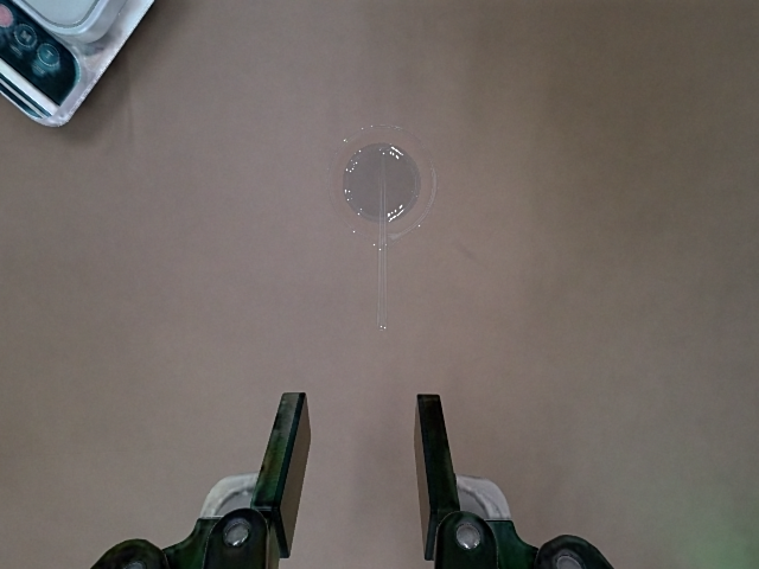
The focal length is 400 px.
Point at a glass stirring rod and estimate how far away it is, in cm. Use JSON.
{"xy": [382, 223], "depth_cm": 21.8}
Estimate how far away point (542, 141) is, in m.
0.27
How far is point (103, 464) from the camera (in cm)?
32.8
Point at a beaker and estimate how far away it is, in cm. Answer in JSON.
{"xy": [358, 160], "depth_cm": 24.4}
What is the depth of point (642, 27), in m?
0.25
